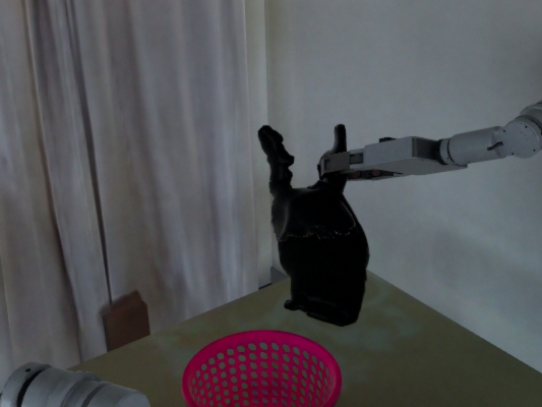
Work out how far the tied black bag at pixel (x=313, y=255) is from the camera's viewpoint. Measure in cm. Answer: about 169 centimeters
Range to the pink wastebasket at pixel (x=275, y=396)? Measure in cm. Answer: about 154 centimeters
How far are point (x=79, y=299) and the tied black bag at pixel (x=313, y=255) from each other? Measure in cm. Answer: about 126 centimeters
